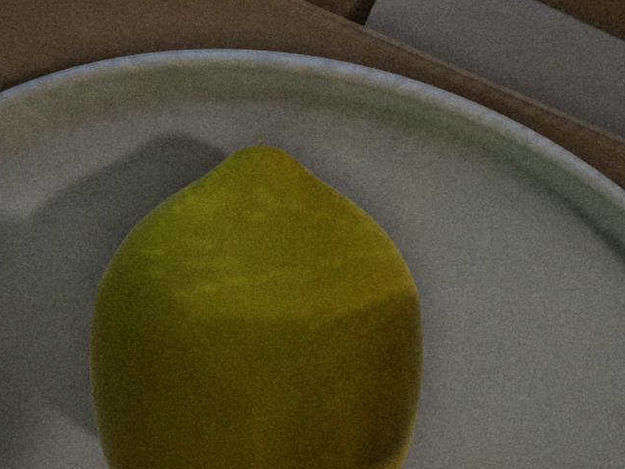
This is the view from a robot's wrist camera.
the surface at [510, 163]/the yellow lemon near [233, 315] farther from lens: the surface at [510, 163]
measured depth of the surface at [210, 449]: 11 centimetres
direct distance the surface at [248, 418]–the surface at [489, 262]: 7 centimetres
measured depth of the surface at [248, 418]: 11 centimetres
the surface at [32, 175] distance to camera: 17 centimetres
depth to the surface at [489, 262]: 16 centimetres
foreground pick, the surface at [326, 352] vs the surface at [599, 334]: the surface at [326, 352]
